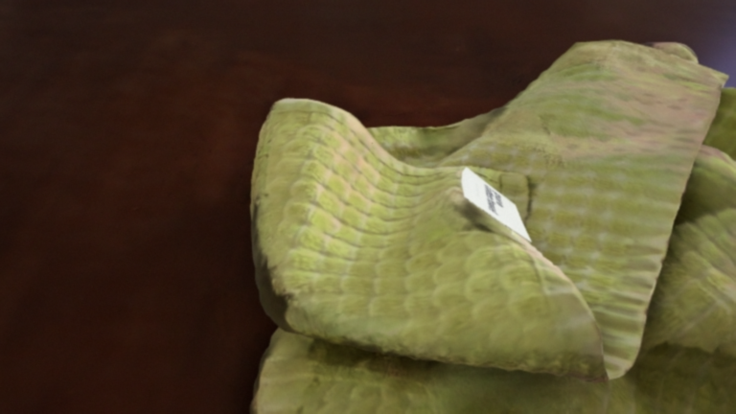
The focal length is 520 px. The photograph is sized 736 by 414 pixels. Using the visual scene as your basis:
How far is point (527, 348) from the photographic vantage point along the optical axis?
5.44 inches

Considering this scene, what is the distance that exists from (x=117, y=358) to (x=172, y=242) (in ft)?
0.204

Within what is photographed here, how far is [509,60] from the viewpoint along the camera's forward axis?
1.291 ft

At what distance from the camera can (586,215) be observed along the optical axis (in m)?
0.197

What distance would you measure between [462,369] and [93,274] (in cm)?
16.9

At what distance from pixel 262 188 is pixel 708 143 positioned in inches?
8.50

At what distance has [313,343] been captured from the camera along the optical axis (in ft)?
0.606

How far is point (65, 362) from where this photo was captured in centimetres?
20.0

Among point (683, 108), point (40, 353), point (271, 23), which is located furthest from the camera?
point (271, 23)

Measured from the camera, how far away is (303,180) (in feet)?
0.638

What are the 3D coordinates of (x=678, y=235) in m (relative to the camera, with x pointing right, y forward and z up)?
(0.111, 0.185, -0.010)

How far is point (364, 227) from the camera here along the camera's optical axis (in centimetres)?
19.6

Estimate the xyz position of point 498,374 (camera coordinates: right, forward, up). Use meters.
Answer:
(0.042, 0.164, -0.053)

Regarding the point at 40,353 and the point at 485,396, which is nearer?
the point at 485,396

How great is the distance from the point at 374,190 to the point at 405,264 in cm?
5.1

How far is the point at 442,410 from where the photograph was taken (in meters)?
0.160

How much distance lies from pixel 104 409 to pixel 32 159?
0.567ft

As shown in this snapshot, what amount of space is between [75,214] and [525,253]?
0.730ft

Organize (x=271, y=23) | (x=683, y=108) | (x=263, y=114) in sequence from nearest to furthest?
1. (x=683, y=108)
2. (x=263, y=114)
3. (x=271, y=23)

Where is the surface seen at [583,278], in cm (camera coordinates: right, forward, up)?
(7.4, 17.6, -2.4)

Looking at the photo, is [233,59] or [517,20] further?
[517,20]

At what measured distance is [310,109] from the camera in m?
0.218

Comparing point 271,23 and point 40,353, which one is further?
point 271,23
